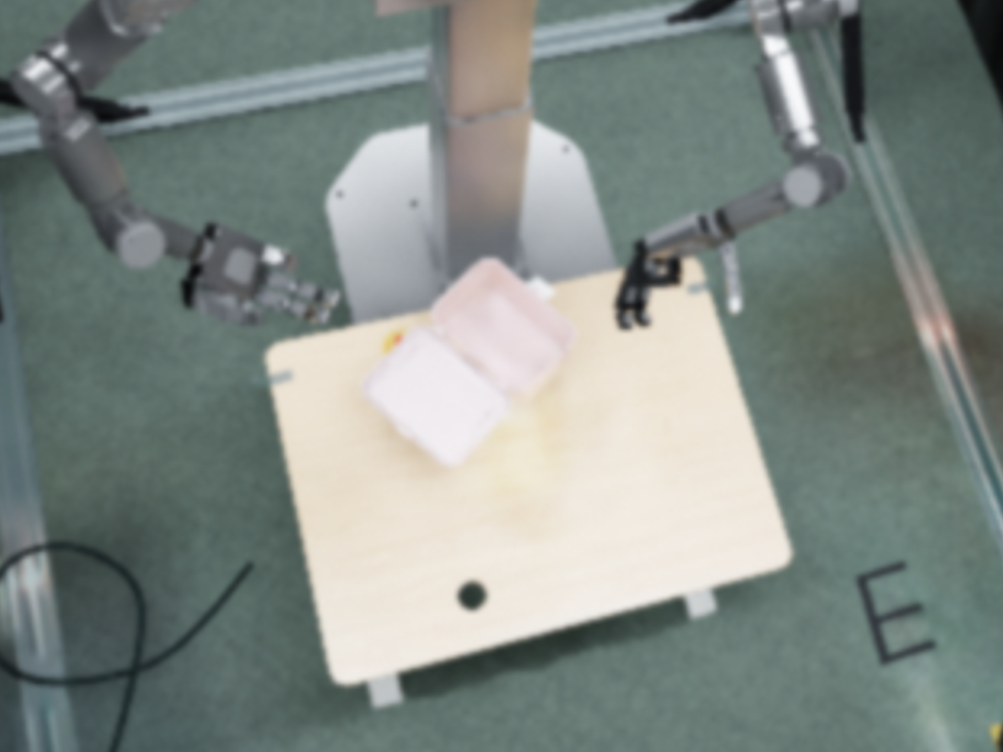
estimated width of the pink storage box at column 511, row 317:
0.22 meters
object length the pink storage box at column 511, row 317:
0.35 meters
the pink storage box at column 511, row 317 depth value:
2.49 meters
